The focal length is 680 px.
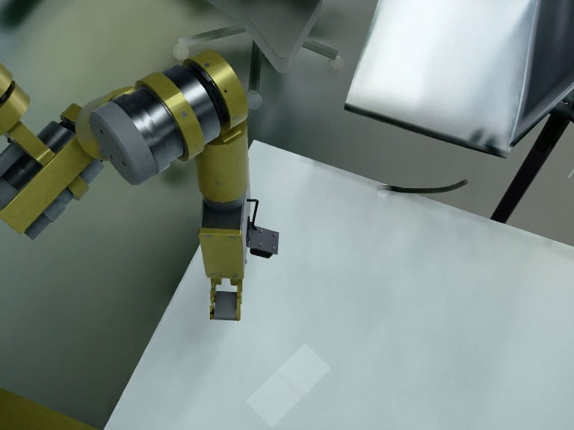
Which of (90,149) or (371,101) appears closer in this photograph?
(90,149)

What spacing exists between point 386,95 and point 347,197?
16.6cm

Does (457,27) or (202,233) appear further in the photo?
(457,27)

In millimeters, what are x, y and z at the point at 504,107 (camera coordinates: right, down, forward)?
(321, -159, 1001)

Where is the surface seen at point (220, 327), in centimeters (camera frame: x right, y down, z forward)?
(-9.1, 15.4, 92.9)

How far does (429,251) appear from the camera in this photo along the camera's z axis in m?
1.001

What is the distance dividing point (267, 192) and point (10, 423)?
0.701 metres

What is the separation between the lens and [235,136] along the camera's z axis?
55.3 cm

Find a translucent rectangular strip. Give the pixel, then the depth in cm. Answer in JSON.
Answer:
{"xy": [303, 367], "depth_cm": 90.0}

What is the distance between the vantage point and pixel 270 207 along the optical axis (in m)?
1.030

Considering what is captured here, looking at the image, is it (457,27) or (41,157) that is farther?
(457,27)

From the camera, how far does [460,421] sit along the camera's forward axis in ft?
2.878

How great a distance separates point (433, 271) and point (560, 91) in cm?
30.0

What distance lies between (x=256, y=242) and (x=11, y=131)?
0.276m

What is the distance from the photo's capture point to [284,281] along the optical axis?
968mm

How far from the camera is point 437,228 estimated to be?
1.023 m

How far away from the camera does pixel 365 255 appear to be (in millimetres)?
994

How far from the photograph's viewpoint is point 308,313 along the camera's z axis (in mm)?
944
